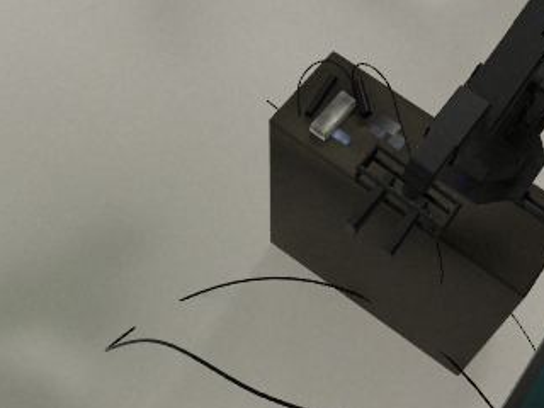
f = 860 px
How far away from the viewer does the spot at (434, 169) sit? 82.6 centimeters
Compare the spot at (507, 184) with the spot at (459, 99): which one is closer to the camera? the spot at (459, 99)
is the spot at (464, 97) more distant from the lens than the spot at (186, 298)
(yes/no) no
please estimate depth for the spot at (531, 31) 90.0 centimeters
